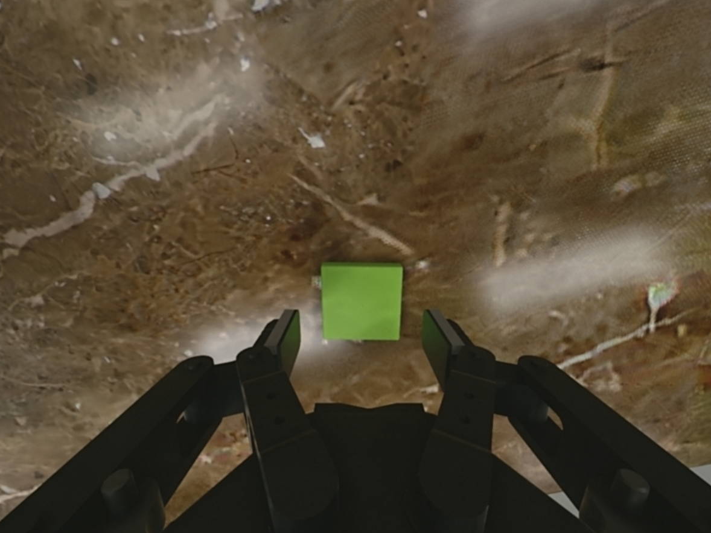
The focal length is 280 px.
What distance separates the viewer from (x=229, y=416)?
0.663ft

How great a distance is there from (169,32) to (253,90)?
46mm

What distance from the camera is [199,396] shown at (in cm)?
9.0

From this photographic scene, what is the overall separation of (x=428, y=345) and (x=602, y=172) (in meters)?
0.14

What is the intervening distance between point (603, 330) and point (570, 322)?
0.077 ft

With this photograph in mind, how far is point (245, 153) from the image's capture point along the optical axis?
153mm

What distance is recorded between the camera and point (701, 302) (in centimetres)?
18.0

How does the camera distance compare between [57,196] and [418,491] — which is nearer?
[418,491]

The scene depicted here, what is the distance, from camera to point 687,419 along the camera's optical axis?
0.20 m

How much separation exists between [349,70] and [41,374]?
0.28 m

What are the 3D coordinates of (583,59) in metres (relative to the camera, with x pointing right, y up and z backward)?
(0.115, 0.104, -0.143)

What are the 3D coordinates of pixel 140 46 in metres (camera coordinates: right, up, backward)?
(-0.108, 0.110, -0.139)

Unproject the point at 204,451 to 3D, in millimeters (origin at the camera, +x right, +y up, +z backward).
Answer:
(-117, -143, -211)

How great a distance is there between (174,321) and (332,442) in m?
0.16

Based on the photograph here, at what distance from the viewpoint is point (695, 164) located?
0.515 feet

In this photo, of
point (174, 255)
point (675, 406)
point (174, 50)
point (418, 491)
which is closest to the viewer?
point (418, 491)

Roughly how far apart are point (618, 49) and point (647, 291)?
14.0 cm

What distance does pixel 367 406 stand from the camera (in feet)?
0.66

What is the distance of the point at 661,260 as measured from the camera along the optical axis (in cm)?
17.2

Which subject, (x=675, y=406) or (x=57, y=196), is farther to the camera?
(x=675, y=406)

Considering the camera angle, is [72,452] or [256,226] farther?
[72,452]

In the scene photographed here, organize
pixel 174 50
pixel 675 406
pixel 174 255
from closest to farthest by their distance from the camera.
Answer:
pixel 174 50 < pixel 174 255 < pixel 675 406

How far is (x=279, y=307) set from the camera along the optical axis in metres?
0.18
